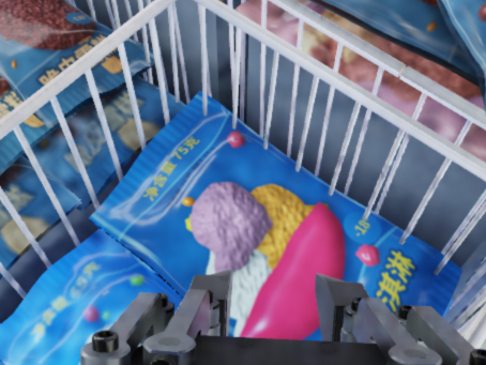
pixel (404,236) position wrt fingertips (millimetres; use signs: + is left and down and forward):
(-66, -3, 56)
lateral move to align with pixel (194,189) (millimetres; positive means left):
40
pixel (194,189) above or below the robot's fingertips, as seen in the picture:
above
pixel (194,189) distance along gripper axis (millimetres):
74
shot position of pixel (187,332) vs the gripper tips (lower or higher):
lower
